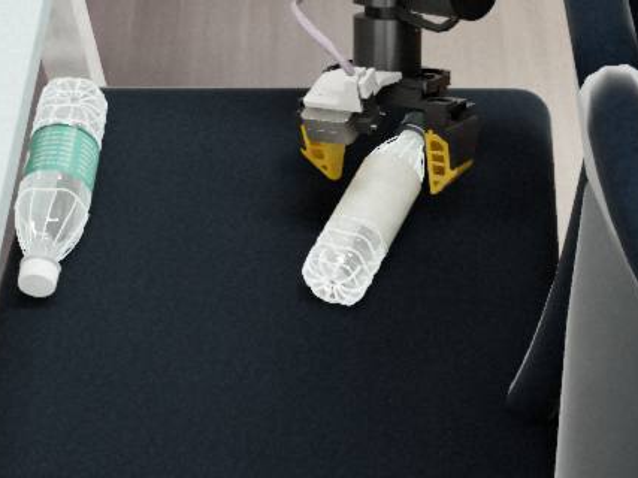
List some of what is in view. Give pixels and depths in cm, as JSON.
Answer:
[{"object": "clear water bottle", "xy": [363, 205], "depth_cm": 108.4}]

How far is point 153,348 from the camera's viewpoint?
1067 millimetres

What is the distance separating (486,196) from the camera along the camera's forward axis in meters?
1.151

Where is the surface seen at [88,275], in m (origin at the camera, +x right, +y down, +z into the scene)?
(-0.192, 0.031, 1.122)

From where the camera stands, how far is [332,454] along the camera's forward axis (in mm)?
991

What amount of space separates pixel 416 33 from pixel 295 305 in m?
0.241

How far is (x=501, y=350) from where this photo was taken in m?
1.043

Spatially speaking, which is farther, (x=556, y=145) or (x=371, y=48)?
(x=556, y=145)

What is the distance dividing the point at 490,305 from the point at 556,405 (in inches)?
4.57

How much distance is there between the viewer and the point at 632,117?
0.514 metres

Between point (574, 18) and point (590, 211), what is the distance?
0.230 meters

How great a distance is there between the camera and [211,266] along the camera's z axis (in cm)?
112.0

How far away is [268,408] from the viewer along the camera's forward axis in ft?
3.353

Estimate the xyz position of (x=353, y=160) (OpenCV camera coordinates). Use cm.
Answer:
(3.1, -7.0, 119.0)

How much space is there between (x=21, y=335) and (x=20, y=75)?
27.3cm

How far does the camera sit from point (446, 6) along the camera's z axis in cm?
100.8

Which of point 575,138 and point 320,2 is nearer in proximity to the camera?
point 575,138

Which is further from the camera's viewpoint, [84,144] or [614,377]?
[84,144]
